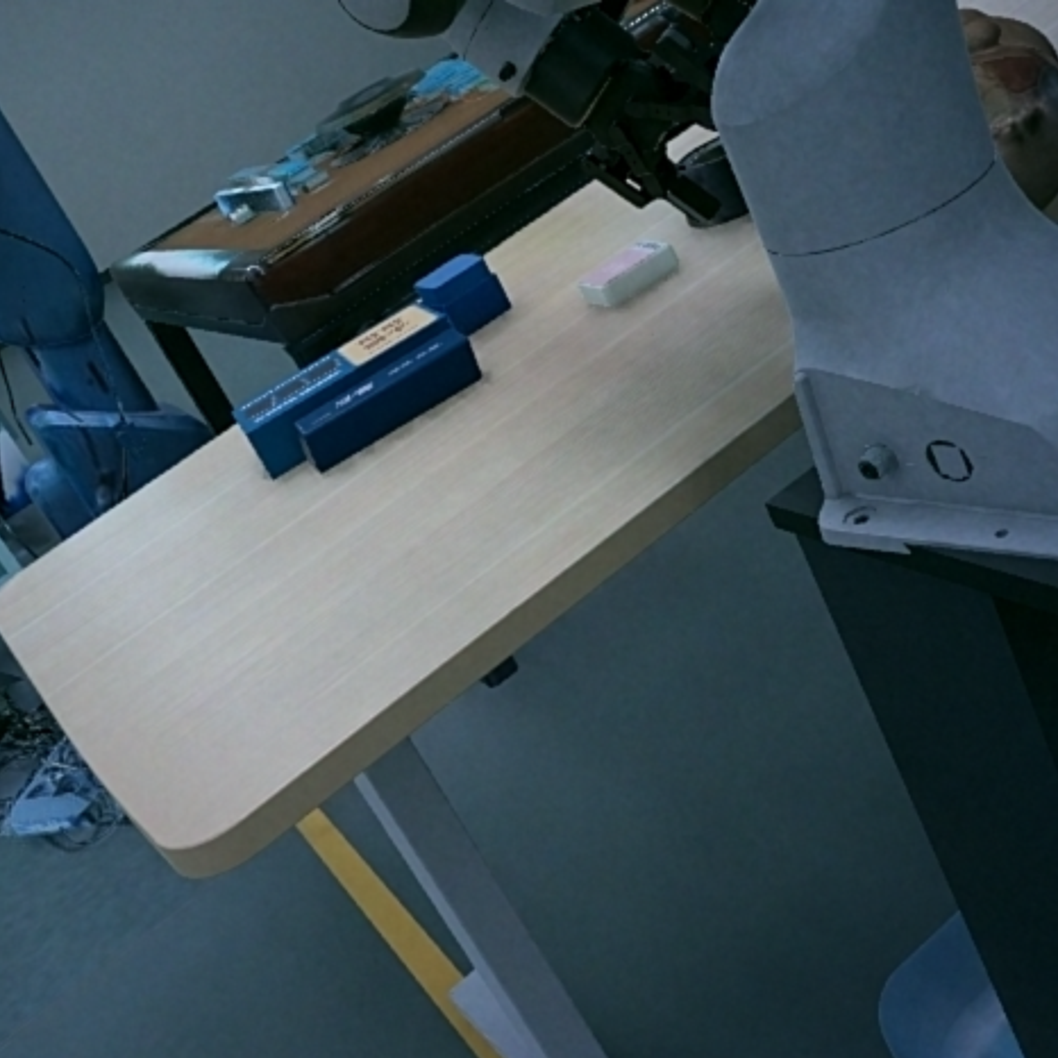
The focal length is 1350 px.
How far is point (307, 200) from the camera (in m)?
2.274
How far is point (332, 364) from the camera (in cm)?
124.9
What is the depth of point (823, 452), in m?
0.673
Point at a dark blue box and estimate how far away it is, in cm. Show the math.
Position in the image: (346, 414)
Edge pixels: (304, 449), (472, 349)
Apparent size = sqrt((472 - 304)^2 + (449 - 349)^2) = 196 px
Physical size: about 16.7 cm
Distance = focal length * physical size / apparent size = 1350 * 16.7 / 196 = 115.0 cm
